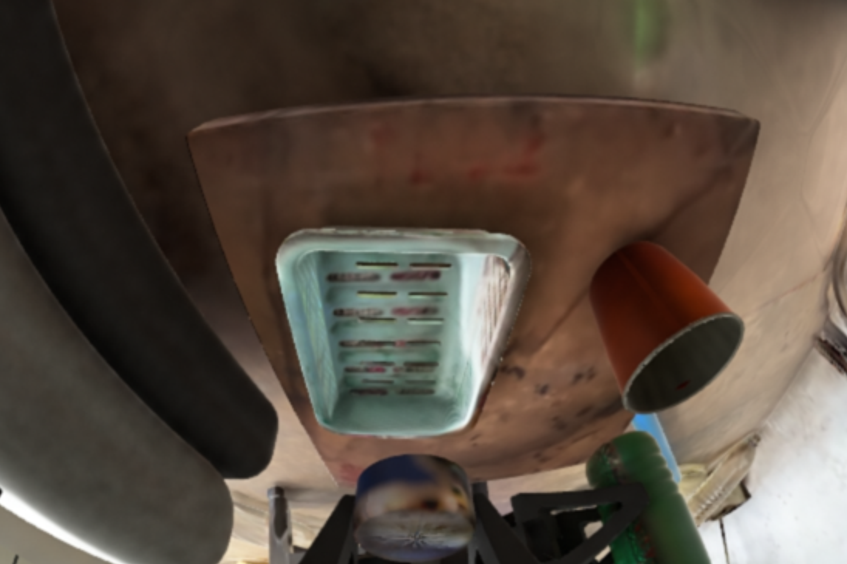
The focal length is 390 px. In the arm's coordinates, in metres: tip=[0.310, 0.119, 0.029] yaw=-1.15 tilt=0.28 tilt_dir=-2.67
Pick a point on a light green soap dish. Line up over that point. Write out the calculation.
Light green soap dish: at (322, 255)
Spot straight below the gripper: (403, 276)
Offset right in the picture ≈ -0.036 m
Offset up in the picture ≈ 0.013 m
Picture right, in the arm's axes = (cos(yaw), sin(yaw)) = (cos(-1.15), sin(-1.15)) = (0.408, -0.913)
Picture up, in the arm's axes = (-sin(yaw), cos(yaw)) = (0.913, 0.408)
Move = offset right * picture right + offset up * picture up = -0.036 * (0.408, -0.913) + 0.013 * (0.913, 0.408) = (-0.003, 0.038) m
New position = tip + move = (0.310, 0.119) + (-0.003, 0.038) = (0.307, 0.157) m
Distance to move = sqrt((-0.003)^2 + 0.038^2) = 0.038 m
Lined up to begin with (within 0.02 m)? 0.038 >= 0.02, so no
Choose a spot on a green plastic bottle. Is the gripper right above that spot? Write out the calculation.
Green plastic bottle: at (656, 555)
Spot straight below the gripper: (403, 276)
Offset right in the picture ≈ 0.128 m
Offset up in the picture ≈ -0.099 m
Picture right, in the arm's axes = (cos(yaw), sin(yaw)) = (cos(-1.15), sin(-1.15)) = (0.408, -0.913)
Picture up, in the arm's axes = (-sin(yaw), cos(yaw)) = (0.913, 0.408)
Move = offset right * picture right + offset up * picture up = 0.128 * (0.408, -0.913) + (-0.099) * (0.913, 0.408) = (-0.038, -0.157) m
New position = tip + move = (0.310, 0.119) + (-0.038, -0.157) = (0.272, -0.038) m
Distance to move = sqrt((-0.038)^2 + (-0.157)^2) = 0.162 m
Lined up (within 0.02 m)? 0.162 >= 0.02, so no
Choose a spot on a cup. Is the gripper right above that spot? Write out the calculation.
Cup: at (666, 311)
Spot straight below the gripper: (403, 276)
Offset right in the picture ≈ 0.101 m
Offset up in the picture ≈ 0.016 m (measured in the arm's xy plane; from this camera angle, the point appears below the landing spot)
Picture right, in the arm's axes = (cos(yaw), sin(yaw)) = (cos(-1.15), sin(-1.15)) = (0.408, -0.913)
Picture up, in the arm's axes = (-sin(yaw), cos(yaw)) = (0.913, 0.408)
Move = offset right * picture right + offset up * picture up = 0.101 * (0.408, -0.913) + 0.016 * (0.913, 0.408) = (0.056, -0.086) m
New position = tip + move = (0.310, 0.119) + (0.056, -0.086) = (0.366, 0.033) m
Distance to move = sqrt(0.056^2 + (-0.086)^2) = 0.103 m
Lined up (within 0.02 m)? 0.103 >= 0.02, so no
